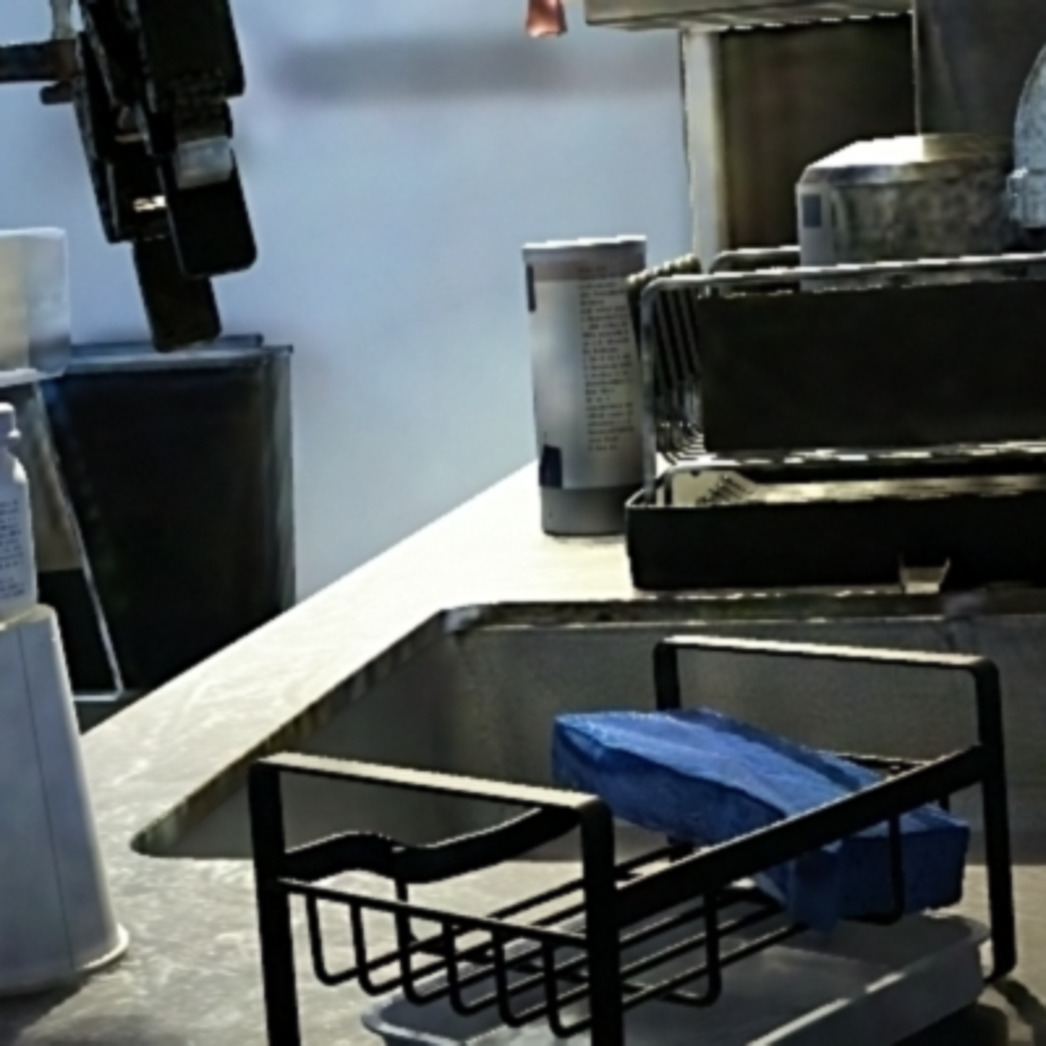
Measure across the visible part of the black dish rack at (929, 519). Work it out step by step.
Real span ~ 16.8 cm
Opposite edges: (861, 264), (861, 585)
Span in pixels = 585 - 264 = 321 px
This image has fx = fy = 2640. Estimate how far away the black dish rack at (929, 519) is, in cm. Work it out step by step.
Depth = focal length * real span / span in pixels = 2640 * 16.8 / 321 = 138.2 cm
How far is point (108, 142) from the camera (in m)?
0.835
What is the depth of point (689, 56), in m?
2.312
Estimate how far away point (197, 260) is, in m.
0.766
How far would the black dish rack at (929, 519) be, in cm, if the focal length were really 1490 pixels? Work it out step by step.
Depth = focal length * real span / span in pixels = 1490 * 16.8 / 321 = 78.0 cm
